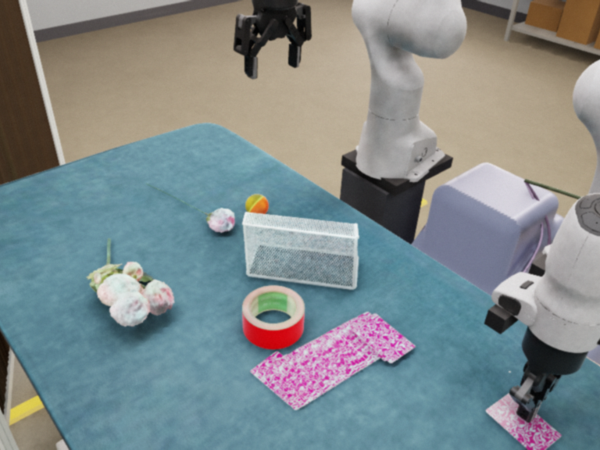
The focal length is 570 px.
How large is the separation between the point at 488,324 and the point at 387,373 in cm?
19.3

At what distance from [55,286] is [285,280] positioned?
40.6cm

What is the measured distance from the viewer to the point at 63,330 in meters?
0.922

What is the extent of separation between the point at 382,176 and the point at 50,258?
27.80 inches

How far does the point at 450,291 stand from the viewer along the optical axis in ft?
3.380

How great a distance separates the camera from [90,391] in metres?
0.831

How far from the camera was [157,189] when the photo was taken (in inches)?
49.55

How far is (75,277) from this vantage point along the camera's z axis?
102.2cm

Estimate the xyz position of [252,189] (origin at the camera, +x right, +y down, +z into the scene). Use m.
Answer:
(-0.105, -0.079, 1.272)

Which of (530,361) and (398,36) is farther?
(398,36)

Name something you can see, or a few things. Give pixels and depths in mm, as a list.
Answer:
- white mesh holder (253,217): 1009 mm
- pink patterned rectangle (343,352): 902 mm
- red tape roll (292,307): 946 mm
- pink flower bouquet (112,285): 872 mm

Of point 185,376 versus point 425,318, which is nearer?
point 185,376

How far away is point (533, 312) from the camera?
0.700 m

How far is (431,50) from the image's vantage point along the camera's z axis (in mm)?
1074

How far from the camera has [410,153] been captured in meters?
1.253

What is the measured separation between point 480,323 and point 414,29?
54.8 centimetres

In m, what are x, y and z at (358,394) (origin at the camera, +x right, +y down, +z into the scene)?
(0.087, 0.249, 0.845)

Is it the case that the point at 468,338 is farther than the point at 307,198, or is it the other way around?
the point at 307,198
